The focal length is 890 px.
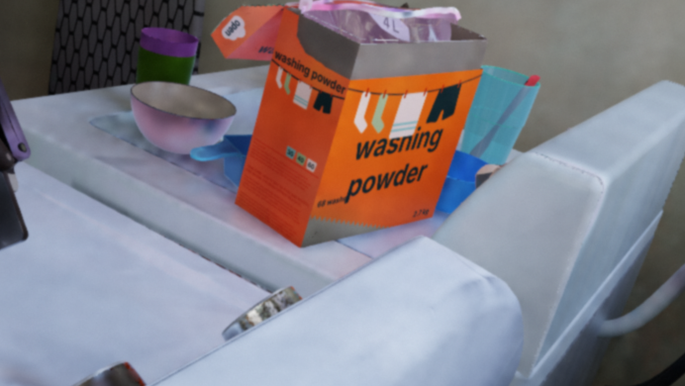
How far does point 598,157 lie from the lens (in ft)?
2.540

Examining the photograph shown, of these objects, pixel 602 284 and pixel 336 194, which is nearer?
pixel 336 194

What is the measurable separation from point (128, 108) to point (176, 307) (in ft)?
1.586

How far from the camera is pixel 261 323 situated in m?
0.410

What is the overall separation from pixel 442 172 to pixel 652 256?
0.580m

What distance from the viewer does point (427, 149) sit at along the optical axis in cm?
96.8

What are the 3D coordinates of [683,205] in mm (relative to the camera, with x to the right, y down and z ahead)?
(532, 19, 1394)

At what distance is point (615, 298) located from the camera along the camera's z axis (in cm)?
117.6

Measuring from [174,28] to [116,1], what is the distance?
158 millimetres

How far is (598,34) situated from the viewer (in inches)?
55.25

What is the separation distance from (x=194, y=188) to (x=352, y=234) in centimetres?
17.8

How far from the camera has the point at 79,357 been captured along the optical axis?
63.3cm

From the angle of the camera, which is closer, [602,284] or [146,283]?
[146,283]

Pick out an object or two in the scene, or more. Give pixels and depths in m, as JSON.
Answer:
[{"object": "cup", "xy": [172, 48], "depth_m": 1.089}, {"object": "bowl", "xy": [197, 114], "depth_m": 1.088}, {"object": "orange box", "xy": [348, 129], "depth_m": 0.846}]

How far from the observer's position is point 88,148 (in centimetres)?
98.4

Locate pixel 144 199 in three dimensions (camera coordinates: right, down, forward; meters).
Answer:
(-0.209, 0.007, 0.933)

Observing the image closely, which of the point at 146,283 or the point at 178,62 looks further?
the point at 178,62

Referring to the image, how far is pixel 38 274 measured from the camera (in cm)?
72.1
